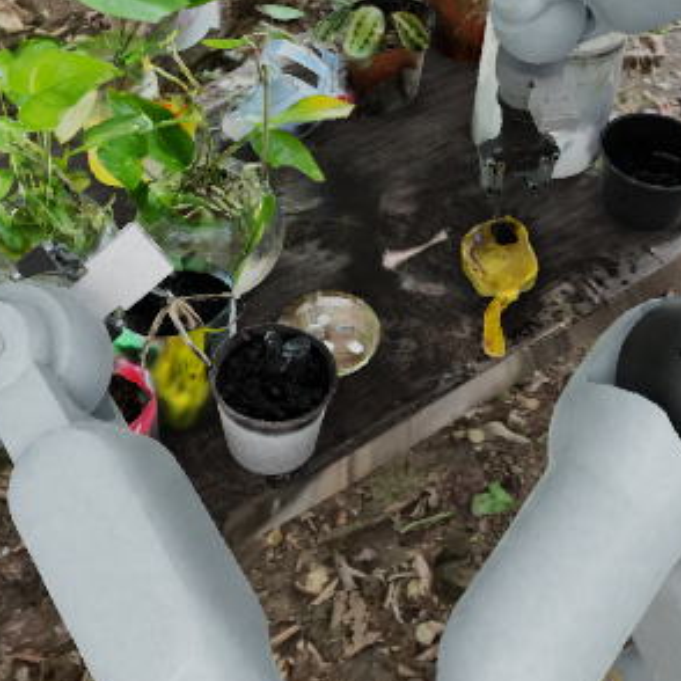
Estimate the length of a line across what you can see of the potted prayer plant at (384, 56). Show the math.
Actual size ≈ 16.1 cm
Edges: (361, 0), (405, 106)
Size in pixels = √((405 − 361)² + (106 − 0)²) = 115 px
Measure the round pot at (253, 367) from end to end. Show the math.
Actual size ≈ 14.2 cm
Edges: (241, 465), (291, 326)
Size in pixels = √((291 − 241)² + (465 − 326)²) = 148 px
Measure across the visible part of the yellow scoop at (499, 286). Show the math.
Actual size ≈ 6.8 cm
Edges: (479, 292), (537, 277)
Size in pixels = √((537 − 479)² + (292 − 277)²) = 60 px
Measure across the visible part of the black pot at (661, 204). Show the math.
Actual size ≈ 15.4 cm
Edges: (655, 113), (655, 231)
Size in pixels = 231 − 113 = 118 px
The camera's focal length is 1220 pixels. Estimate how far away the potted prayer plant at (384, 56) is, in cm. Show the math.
Distance from the camera = focal length × actual size ÷ size in pixels = 1220 × 16.1 ÷ 115 = 170.8 cm
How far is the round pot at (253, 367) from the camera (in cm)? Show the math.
Distance from the camera = focal length × actual size ÷ size in pixels = 1220 × 14.2 ÷ 148 = 117.1 cm
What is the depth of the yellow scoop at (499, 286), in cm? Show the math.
Distance from the camera = focal length × actual size ÷ size in pixels = 1220 × 6.8 ÷ 60 = 138.3 cm
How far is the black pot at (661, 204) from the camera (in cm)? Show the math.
Distance from the camera = focal length × actual size ÷ size in pixels = 1220 × 15.4 ÷ 118 = 159.2 cm
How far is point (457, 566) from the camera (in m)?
1.904
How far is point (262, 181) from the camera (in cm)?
129.6
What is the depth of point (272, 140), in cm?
136.0
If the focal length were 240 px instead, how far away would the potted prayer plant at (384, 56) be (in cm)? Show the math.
Distance from the camera = focal length × actual size ÷ size in pixels = 240 × 16.1 ÷ 115 = 33.6 cm
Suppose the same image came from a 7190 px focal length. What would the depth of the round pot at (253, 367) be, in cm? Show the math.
Distance from the camera = focal length × actual size ÷ size in pixels = 7190 × 14.2 ÷ 148 = 689.9 cm
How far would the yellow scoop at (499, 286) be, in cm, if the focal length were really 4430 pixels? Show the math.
Distance from the camera = focal length × actual size ÷ size in pixels = 4430 × 6.8 ÷ 60 = 502.1 cm
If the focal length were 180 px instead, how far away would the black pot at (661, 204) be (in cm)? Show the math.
Distance from the camera = focal length × actual size ÷ size in pixels = 180 × 15.4 ÷ 118 = 23.5 cm
